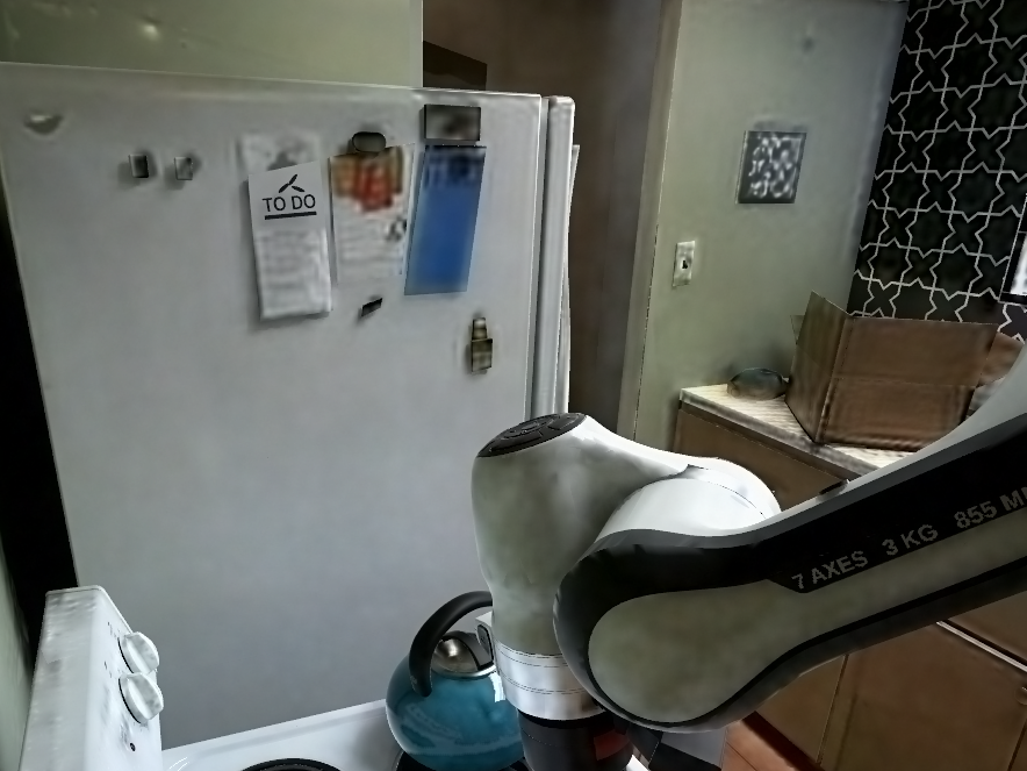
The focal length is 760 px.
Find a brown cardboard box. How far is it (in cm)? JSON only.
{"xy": [877, 384], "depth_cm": 182.7}
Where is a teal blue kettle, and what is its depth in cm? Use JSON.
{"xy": [416, 706], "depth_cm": 87.2}
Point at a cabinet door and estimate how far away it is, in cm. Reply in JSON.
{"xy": [932, 721], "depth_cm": 171.7}
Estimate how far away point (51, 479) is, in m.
1.634
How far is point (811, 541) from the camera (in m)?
0.301
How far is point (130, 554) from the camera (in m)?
1.052
